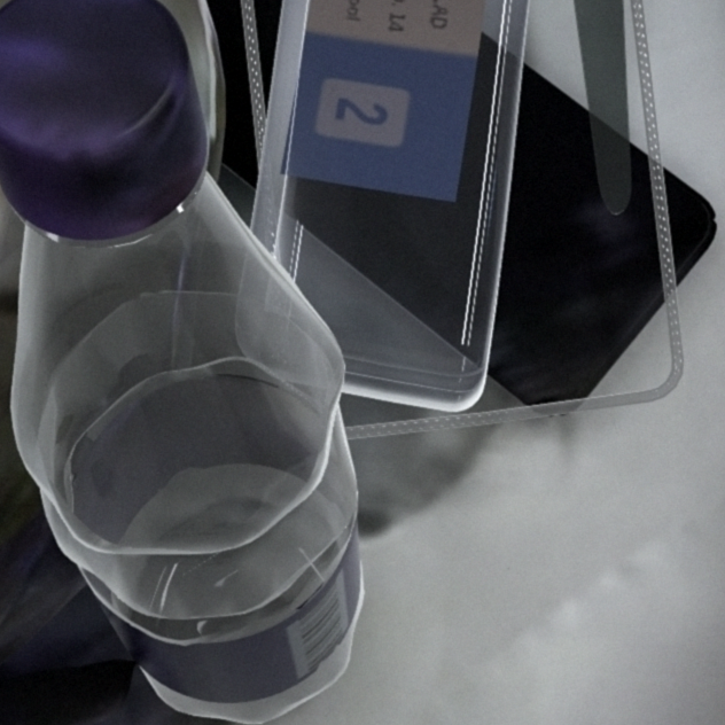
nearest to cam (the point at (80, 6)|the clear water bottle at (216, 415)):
The point at (80, 6).
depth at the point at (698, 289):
42 cm.
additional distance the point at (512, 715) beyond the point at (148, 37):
20 cm.
